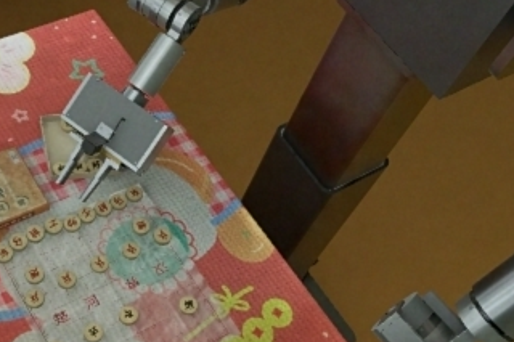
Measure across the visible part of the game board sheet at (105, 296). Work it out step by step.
Real size: about 26.9 cm
Endpoints: (35, 336), (186, 251)
Size in the image = sqrt((186 - 35)^2 + (336 - 251)^2) = 173 px
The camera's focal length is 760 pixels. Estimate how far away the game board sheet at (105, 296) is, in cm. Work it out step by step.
Distance = focal length * real size / size in the image = 760 * 26.9 / 173 = 118.2 cm
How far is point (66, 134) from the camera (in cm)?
128.2
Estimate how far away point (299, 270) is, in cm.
166.5
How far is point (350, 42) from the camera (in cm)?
113.3
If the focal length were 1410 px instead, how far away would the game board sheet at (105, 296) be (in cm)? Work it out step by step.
Distance = focal length * real size / size in the image = 1410 * 26.9 / 173 = 219.2 cm
